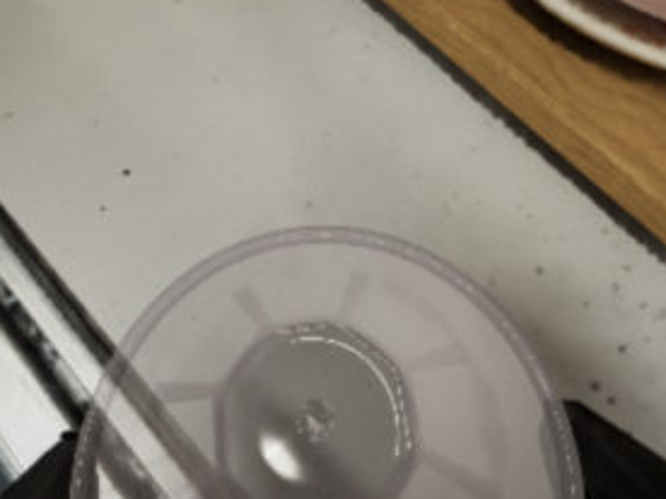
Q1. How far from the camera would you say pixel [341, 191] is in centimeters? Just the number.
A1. 18.8

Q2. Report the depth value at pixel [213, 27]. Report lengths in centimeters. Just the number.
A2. 20.4

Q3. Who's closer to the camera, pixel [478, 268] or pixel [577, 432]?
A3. pixel [577, 432]

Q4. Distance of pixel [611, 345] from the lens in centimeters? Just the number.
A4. 18.0

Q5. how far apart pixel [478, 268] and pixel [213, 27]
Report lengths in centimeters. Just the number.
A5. 15.6

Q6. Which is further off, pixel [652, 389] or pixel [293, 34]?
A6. pixel [293, 34]

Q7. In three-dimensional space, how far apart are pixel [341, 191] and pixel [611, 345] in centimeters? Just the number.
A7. 11.3

